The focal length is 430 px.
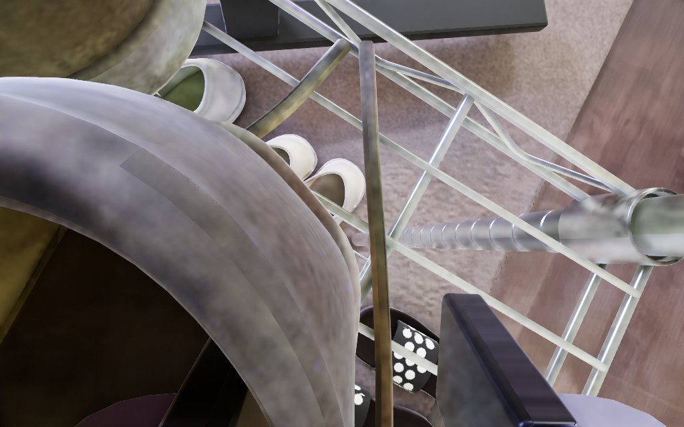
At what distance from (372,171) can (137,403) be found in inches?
4.05

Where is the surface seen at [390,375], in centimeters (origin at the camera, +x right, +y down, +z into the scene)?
(1.5, 5.1, 13.3)

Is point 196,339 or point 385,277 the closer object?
point 196,339

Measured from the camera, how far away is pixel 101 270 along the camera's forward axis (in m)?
0.09

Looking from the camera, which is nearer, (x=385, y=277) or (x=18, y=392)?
(x=18, y=392)

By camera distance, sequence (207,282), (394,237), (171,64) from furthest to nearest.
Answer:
1. (394,237)
2. (171,64)
3. (207,282)

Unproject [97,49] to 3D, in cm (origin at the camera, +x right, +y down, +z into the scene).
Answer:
(-5.8, -3.9, 10.1)

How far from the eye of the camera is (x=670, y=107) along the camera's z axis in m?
0.86

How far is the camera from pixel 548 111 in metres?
0.81

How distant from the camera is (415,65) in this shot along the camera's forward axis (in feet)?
2.54

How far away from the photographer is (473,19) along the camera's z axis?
2.411 ft

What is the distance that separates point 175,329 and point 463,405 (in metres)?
0.06

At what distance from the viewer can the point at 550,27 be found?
82.4 centimetres

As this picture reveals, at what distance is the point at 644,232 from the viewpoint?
149 mm

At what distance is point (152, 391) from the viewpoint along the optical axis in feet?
0.30

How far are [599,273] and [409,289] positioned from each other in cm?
59.9

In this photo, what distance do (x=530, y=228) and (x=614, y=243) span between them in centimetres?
3.6
